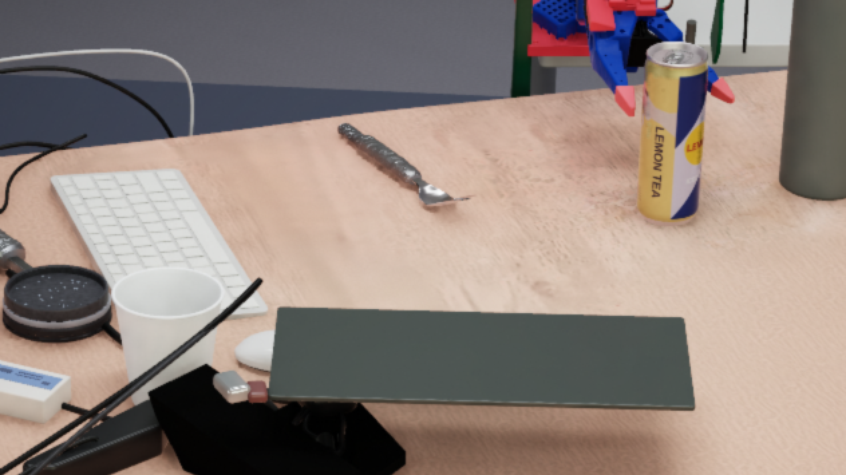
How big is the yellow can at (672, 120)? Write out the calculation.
True span ≈ 15.2 cm
Opposite edges: (666, 226), (678, 41)
Span in pixels = √((678 − 666)² + (226 − 41)²) = 185 px
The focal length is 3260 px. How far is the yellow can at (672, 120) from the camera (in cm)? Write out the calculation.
Distance from the camera = focal length × true span / span in pixels = 3260 × 15.2 / 185 = 267.8 cm
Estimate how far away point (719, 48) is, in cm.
298.2
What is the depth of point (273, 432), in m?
2.312
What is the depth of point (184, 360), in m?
2.372
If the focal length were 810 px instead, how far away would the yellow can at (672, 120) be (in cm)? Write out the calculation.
Distance from the camera = focal length × true span / span in pixels = 810 × 15.2 / 185 = 66.6 cm
